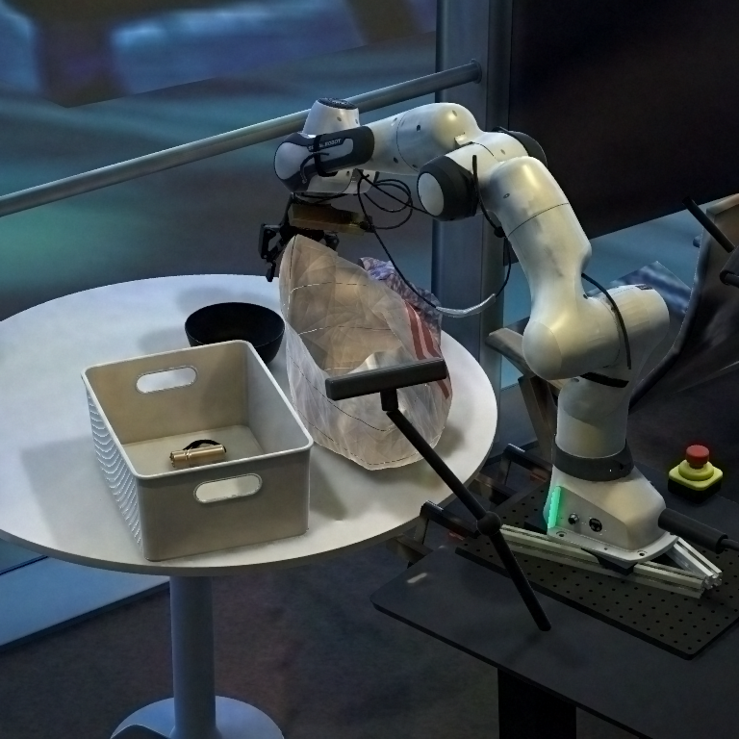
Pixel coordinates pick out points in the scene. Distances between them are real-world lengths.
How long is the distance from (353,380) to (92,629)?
1.764 m

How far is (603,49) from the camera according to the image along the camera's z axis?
5634 mm

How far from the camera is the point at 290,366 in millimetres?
4511

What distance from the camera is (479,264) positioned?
568.6cm

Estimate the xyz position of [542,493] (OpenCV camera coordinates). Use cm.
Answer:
(28.2, 20.2, 433.9)

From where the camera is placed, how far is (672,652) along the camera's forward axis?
3982mm

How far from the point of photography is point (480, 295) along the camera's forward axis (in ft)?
18.759

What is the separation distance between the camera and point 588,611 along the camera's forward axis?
13.337 ft

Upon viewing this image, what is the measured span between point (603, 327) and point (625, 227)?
6.259 ft

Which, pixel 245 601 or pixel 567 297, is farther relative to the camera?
pixel 245 601

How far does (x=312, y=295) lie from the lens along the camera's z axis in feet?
14.828

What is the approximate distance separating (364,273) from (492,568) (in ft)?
1.971

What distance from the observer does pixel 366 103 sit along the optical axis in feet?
17.495

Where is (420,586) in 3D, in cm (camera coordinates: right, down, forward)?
(7.8, 33.7, 413.0)

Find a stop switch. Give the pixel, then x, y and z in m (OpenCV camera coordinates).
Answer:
(689,484), at (0.520, 0.187, 4.325)

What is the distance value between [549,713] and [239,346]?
31.64 inches

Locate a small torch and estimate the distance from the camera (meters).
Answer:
(219, 453), 4.438 meters

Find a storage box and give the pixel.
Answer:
[238,489]

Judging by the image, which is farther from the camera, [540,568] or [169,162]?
[169,162]

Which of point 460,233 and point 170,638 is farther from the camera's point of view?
point 460,233
